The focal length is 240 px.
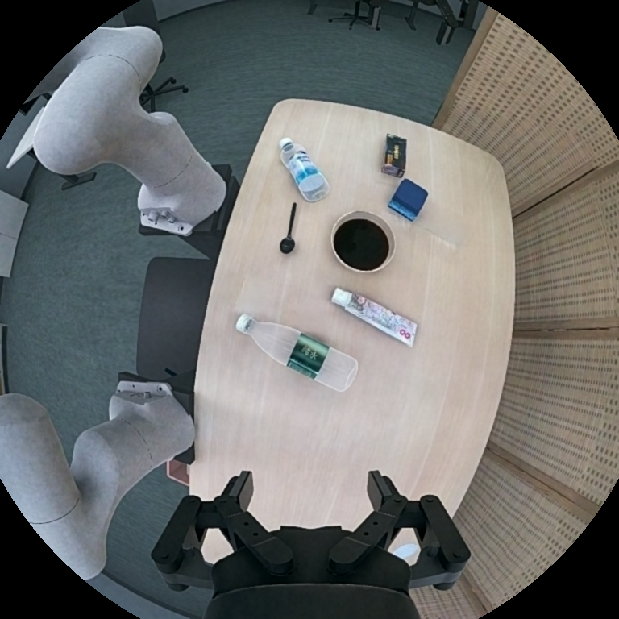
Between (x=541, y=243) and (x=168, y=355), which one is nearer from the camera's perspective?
(x=541, y=243)

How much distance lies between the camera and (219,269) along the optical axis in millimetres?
464

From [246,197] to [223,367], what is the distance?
36.0 cm

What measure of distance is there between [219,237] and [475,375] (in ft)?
2.18

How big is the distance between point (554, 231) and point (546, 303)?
0.876 ft

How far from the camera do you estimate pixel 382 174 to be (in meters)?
0.48

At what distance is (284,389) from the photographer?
445 mm

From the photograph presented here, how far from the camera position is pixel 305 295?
1.503ft

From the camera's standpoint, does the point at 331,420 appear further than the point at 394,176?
No

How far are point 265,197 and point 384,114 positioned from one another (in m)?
0.42

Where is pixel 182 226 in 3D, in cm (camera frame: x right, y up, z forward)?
(-26.9, 17.5, 44.6)

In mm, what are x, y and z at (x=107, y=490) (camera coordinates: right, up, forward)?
(-260, -233, 171)

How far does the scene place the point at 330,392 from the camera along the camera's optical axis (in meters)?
0.44

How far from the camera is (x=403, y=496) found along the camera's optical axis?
106 mm

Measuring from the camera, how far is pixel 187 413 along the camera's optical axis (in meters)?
0.42

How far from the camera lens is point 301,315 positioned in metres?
0.46

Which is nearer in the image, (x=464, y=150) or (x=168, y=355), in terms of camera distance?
(x=464, y=150)
